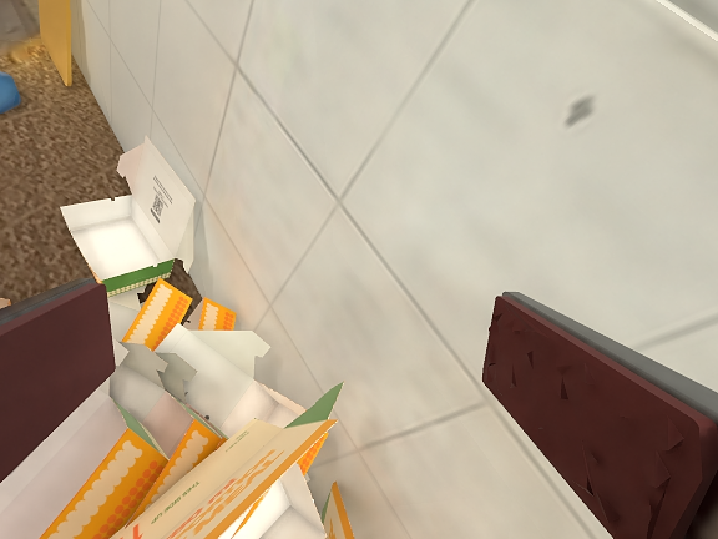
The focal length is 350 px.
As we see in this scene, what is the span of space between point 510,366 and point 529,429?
12 millimetres

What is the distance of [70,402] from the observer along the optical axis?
0.195 ft

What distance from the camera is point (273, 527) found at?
338 millimetres

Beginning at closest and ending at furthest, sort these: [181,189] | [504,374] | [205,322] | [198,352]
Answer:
[504,374], [198,352], [205,322], [181,189]

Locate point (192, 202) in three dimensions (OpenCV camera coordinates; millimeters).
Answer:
(-253, -100, 498)

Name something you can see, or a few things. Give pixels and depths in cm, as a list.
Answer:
- open box (210, 488): 25.9 cm
- yellow cutting board (55, 44): 71.0 cm

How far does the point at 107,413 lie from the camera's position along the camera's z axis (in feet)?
1.12

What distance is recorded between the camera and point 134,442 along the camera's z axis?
26.6cm

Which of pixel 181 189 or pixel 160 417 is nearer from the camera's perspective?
pixel 160 417

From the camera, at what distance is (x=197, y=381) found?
1.350 ft

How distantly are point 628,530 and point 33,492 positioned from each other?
0.46 m

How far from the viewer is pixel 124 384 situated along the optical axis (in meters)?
0.36

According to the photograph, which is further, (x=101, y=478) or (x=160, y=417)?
(x=160, y=417)

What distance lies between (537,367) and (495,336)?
0.01m

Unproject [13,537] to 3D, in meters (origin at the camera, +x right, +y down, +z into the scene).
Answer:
(-0.322, 0.249, 0.286)

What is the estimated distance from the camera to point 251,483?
7.68 inches

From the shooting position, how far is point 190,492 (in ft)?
0.87

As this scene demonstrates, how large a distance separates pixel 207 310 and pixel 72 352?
462mm
